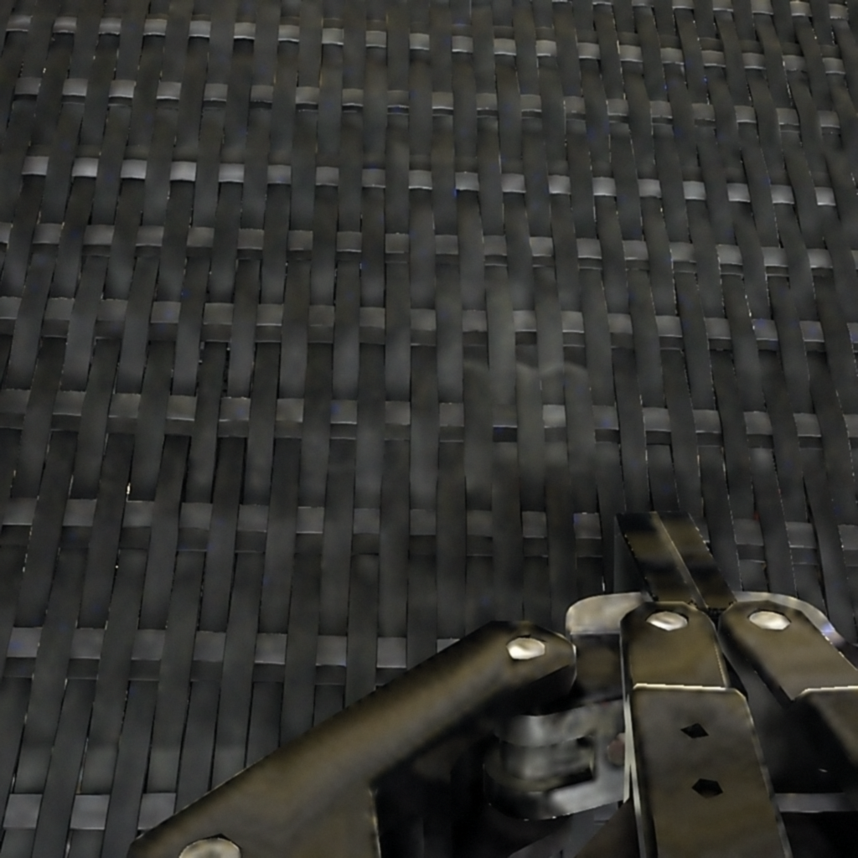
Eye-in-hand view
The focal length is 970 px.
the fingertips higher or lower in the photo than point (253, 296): lower
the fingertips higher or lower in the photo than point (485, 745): higher
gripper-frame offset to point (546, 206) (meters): 0.015 left, 0.057 up and 0.064 forward
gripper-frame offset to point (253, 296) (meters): 0.075 left, 0.041 up and 0.039 forward
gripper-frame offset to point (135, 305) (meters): 0.098 left, 0.040 up and 0.034 forward
